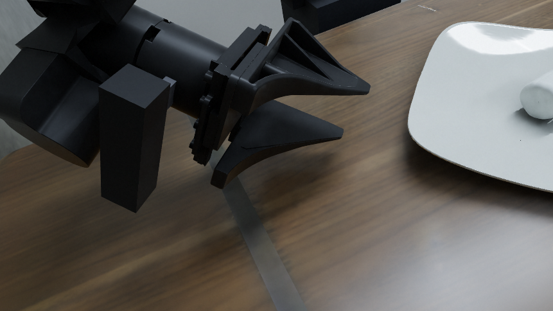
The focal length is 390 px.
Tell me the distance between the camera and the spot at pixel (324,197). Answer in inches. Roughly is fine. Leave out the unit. 13
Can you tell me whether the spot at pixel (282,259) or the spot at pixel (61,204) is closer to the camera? spot at pixel (282,259)
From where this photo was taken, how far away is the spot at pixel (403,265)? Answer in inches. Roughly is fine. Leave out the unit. 11
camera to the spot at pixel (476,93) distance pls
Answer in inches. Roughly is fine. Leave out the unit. 14
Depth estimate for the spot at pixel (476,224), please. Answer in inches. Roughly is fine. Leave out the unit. 11
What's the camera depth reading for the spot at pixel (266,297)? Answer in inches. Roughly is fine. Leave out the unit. 11
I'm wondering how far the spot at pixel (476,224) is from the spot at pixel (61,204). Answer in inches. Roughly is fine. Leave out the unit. 14
